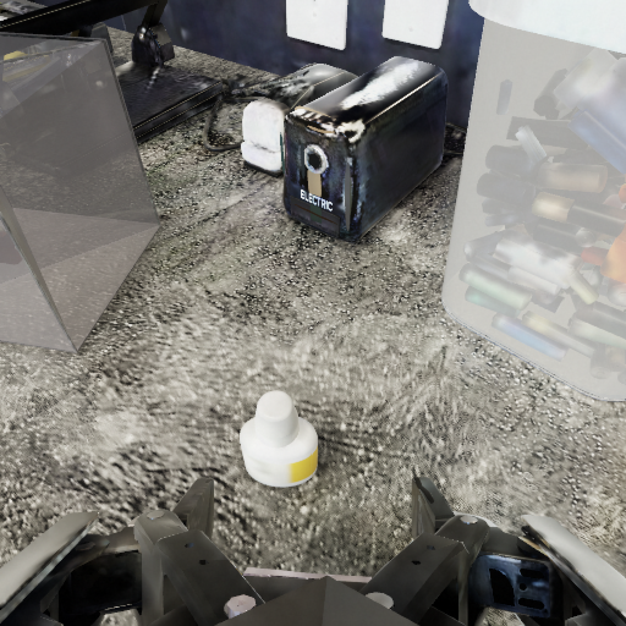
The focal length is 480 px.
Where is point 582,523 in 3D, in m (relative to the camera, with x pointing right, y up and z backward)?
(0.146, -0.114, -0.262)

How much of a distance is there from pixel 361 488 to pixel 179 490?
0.10 metres

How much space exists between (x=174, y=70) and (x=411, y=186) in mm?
378

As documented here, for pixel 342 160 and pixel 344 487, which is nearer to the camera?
pixel 344 487

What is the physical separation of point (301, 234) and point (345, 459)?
0.22m

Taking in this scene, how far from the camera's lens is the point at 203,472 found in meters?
0.28

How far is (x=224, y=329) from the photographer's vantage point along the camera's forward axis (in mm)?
357

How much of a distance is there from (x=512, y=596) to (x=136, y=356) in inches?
11.03

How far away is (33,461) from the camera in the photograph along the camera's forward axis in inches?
11.33

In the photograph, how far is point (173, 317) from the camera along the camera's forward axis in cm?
36.6

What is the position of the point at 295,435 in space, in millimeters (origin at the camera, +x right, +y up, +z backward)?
(-9, -62, -245)

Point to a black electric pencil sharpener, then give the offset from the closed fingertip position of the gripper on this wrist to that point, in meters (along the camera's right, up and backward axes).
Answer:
(353, 174), offset (0.032, 0.180, -0.179)

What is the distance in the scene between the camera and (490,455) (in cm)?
28.9

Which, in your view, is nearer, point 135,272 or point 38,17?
point 135,272

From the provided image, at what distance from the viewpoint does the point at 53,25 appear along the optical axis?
46.9cm

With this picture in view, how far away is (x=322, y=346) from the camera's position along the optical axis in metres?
0.35

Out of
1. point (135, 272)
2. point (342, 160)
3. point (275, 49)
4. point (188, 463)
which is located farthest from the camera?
point (275, 49)

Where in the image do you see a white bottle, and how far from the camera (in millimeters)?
(303,450), 249 millimeters

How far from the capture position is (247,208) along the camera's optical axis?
460mm
